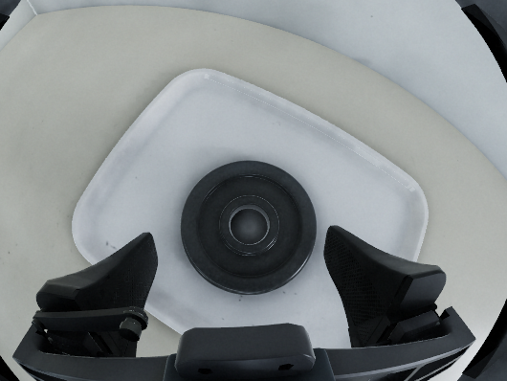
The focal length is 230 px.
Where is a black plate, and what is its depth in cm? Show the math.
Pixel: (204, 218)
Opposite edges: (180, 227), (316, 227)
Apparent size = 316 - 180 = 136 px
Physical size ~ 9.0 cm
Depth = focal length * physical size / apparent size = 230 * 9.0 / 136 = 15.2 cm
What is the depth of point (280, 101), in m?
0.182
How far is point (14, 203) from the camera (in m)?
0.166
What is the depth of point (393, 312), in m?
0.063
